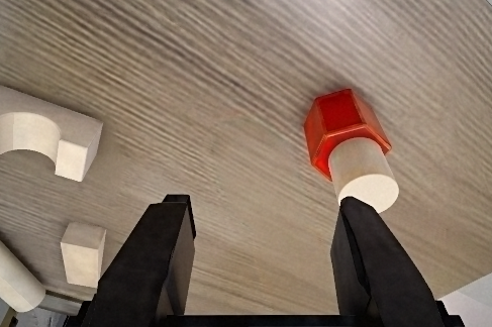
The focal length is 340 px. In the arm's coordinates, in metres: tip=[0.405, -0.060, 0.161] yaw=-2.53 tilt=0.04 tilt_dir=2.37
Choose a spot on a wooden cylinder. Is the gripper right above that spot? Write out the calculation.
Wooden cylinder: pixel (356, 165)
Where the gripper would land: (258, 81)
Error right in the picture ≈ 0.045 m
Error up in the picture ≈ -0.012 m
Picture right, in the arm's axes = (cos(yaw), sin(yaw)) = (cos(-2.53), sin(-2.53)) = (-0.819, -0.574)
Picture up, in the arm's axes = (-sin(yaw), cos(yaw)) = (0.574, -0.819)
Move = error right × picture right + error up × picture up = 0.045 × (-0.819, -0.574) + (-0.012) × (0.574, -0.819) = (-0.044, -0.016) m
New position = tip + move = (0.405, -0.060) + (-0.044, -0.016) = (0.361, -0.076) m
Distance to move = √((-0.044)² + (-0.016)²) = 0.047 m
Lined up (within 0.02 m)? 0.047 ≥ 0.02, so no
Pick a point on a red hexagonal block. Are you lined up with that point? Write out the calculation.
Red hexagonal block: pixel (325, 131)
Where the gripper would land: (258, 81)
Error right in the picture ≈ 0.034 m
Error up in the picture ≈ -0.009 m
Picture right, in the arm's axes = (cos(yaw), sin(yaw)) = (cos(-2.53), sin(-2.53)) = (-0.819, -0.574)
Picture up, in the arm's axes = (-sin(yaw), cos(yaw)) = (0.574, -0.819)
Move = error right × picture right + error up × picture up = 0.034 × (-0.819, -0.574) + (-0.009) × (0.574, -0.819) = (-0.033, -0.012) m
New position = tip + move = (0.405, -0.060) + (-0.033, -0.012) = (0.372, -0.072) m
Distance to move = √((-0.033)² + (-0.012)²) = 0.035 m
Lined up (within 0.02 m)? 0.035 ≥ 0.02, so no
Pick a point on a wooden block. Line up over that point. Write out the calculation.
Wooden block: pixel (86, 254)
Where the gripper would land: (258, 81)
Error right in the picture ≈ -0.140 m
Error up in the picture ≈ -0.142 m
Picture right, in the arm's axes = (cos(yaw), sin(yaw)) = (cos(-2.53), sin(-2.53)) = (-0.819, -0.574)
Picture up, in the arm's axes = (-sin(yaw), cos(yaw)) = (0.574, -0.819)
Move = error right × picture right + error up × picture up = -0.140 × (-0.819, -0.574) + (-0.142) × (0.574, -0.819) = (0.033, 0.197) m
New position = tip + move = (0.405, -0.060) + (0.033, 0.197) = (0.438, 0.137) m
Distance to move = √(0.033² + 0.197²) = 0.200 m
Lined up before moving (within 0.02 m)? 0.200 ≥ 0.02, so no
